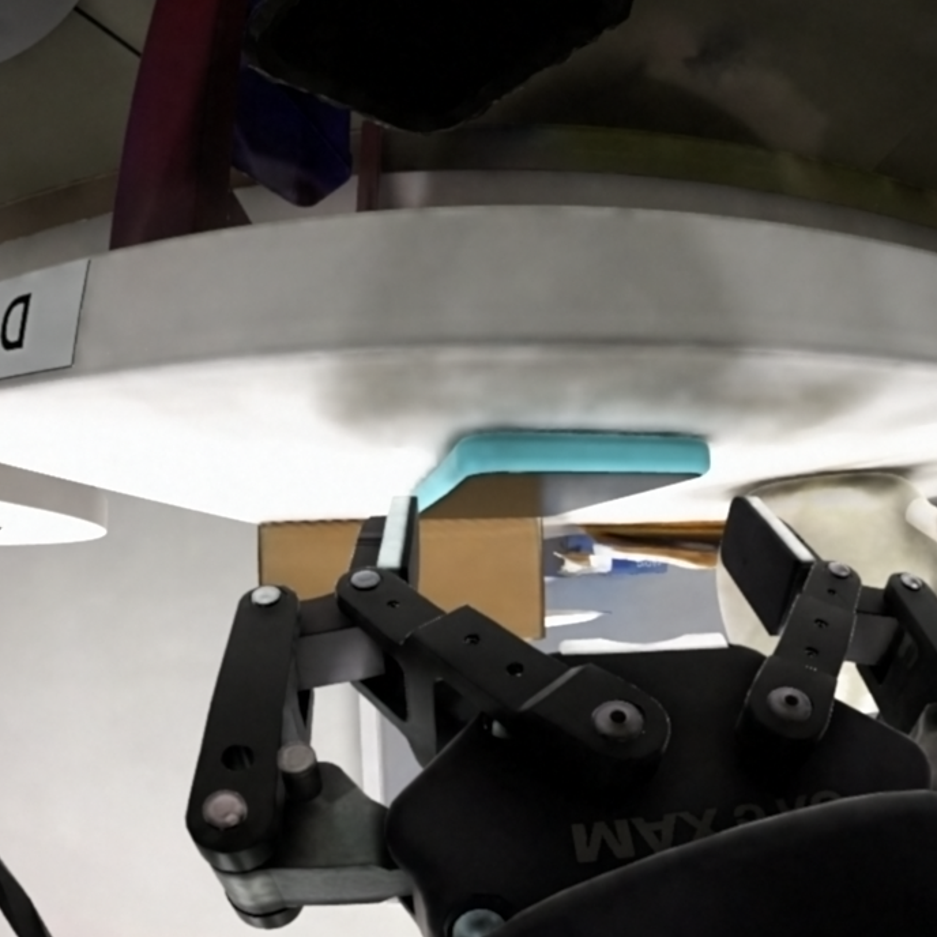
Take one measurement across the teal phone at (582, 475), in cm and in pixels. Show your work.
Actual size ≈ 7.8 cm
Endpoints: (430, 475), (702, 475)
Size in the image = 702 - 430 = 272 px
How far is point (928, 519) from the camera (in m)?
0.181
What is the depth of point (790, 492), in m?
0.228
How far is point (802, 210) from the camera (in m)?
0.921
